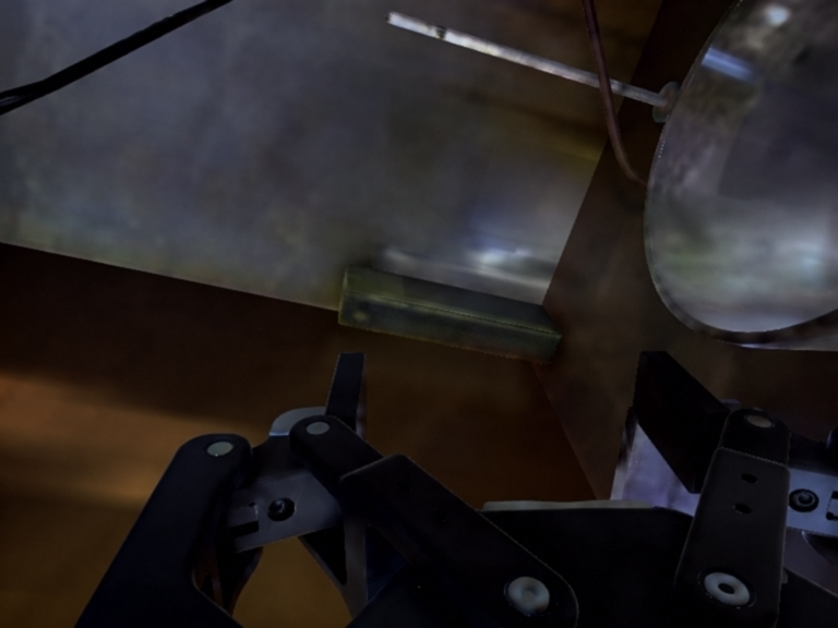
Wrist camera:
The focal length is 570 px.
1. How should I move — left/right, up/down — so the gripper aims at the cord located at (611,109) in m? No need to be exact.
Pointing the fingers straight at the cord located at (611,109) calls for a shift of 0.05 meters to the right and 0.07 meters up.
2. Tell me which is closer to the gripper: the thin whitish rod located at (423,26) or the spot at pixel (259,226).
Of the thin whitish rod located at (423,26) and the spot at pixel (259,226), the one with less distance to the fingertips is the thin whitish rod located at (423,26).
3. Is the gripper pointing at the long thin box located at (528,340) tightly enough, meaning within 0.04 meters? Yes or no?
no
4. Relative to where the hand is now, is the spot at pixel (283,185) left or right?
Compared with the jaws, the spot at pixel (283,185) is off to the left.
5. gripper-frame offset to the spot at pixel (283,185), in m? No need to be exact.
Using the gripper's own axes, the move from the fingertips to the spot at pixel (283,185) is 0.09 meters to the left, 0.03 meters up and 0.17 meters forward.
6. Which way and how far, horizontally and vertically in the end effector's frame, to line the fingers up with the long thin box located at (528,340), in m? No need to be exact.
The sideways and vertical offset from the gripper's axis to the long thin box located at (528,340) is 0.04 meters to the right and 0.05 meters down.
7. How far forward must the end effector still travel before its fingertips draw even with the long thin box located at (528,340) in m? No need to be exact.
Along the gripper's pointing direction, the long thin box located at (528,340) lies ahead of the fingertips by 0.14 meters.
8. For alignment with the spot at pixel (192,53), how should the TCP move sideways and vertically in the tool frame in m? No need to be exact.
The alignment correction needed for the spot at pixel (192,53) in the tool frame is 0.13 meters to the left and 0.10 meters up.
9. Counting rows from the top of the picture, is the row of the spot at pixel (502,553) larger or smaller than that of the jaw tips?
The row number is larger for the spot at pixel (502,553).
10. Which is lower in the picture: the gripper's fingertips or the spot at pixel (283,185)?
The gripper's fingertips are lower in the picture.
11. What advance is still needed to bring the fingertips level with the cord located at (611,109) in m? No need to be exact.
Measured along the approach axis, the fingertips are short of the cord located at (611,109) by 0.08 meters.
